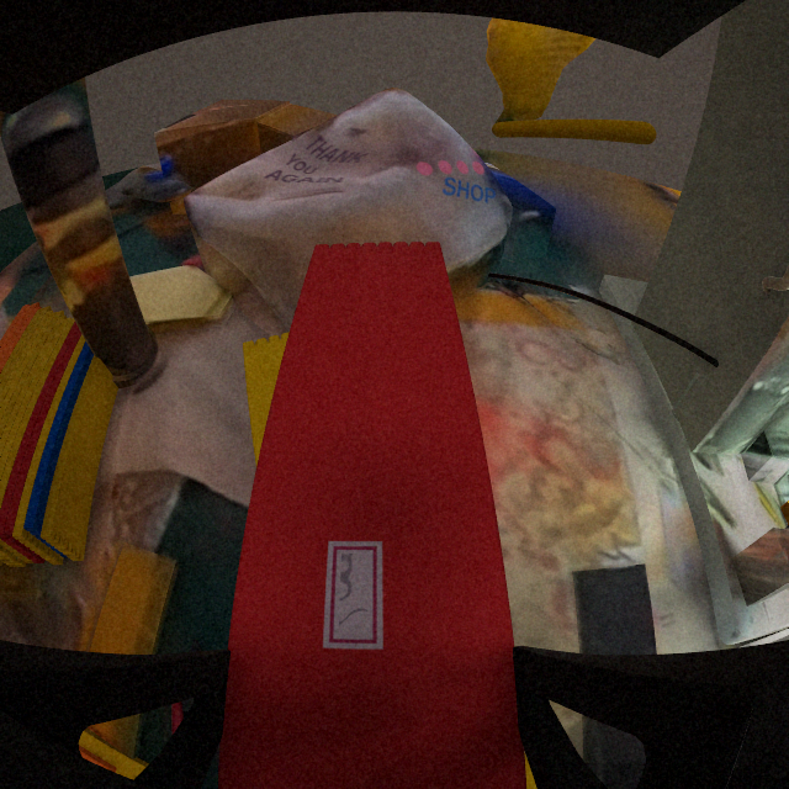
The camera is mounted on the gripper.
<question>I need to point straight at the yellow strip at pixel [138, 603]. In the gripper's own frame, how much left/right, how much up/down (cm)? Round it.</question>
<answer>Left: 14 cm, then down: 3 cm</answer>
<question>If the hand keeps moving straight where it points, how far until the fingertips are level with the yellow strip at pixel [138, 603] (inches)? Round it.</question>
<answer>About 4 in</answer>
